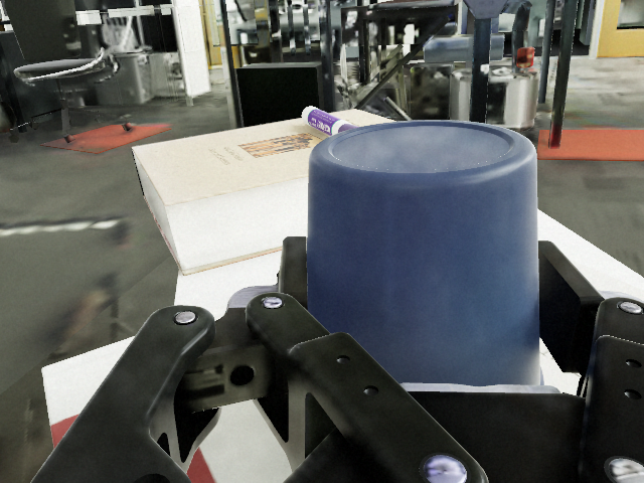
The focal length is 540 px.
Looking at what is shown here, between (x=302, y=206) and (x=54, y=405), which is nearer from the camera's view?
(x=54, y=405)

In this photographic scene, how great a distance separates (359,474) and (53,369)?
185 millimetres

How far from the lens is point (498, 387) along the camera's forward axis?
0.099m

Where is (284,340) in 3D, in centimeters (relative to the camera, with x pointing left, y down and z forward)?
(0.7, 1.9, 10.6)

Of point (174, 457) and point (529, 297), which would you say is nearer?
point (174, 457)

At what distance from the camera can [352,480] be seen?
0.079 meters

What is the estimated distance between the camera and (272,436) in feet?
0.592

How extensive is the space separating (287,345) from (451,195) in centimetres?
4.6

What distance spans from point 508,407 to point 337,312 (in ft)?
0.166

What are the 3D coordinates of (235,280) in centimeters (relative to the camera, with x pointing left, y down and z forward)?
(5.9, 2.7, 37.3)

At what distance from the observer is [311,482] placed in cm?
7.8

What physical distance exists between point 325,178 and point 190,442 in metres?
0.064

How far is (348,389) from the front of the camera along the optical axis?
8.7cm

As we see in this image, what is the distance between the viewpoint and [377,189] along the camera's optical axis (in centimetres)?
11.6

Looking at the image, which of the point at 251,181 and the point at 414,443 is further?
the point at 251,181

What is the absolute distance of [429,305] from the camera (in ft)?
0.399

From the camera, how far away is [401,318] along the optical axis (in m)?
0.124
